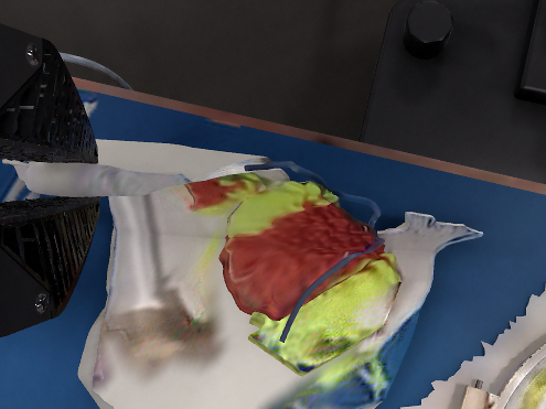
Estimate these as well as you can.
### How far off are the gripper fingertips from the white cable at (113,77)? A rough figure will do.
0.14 metres

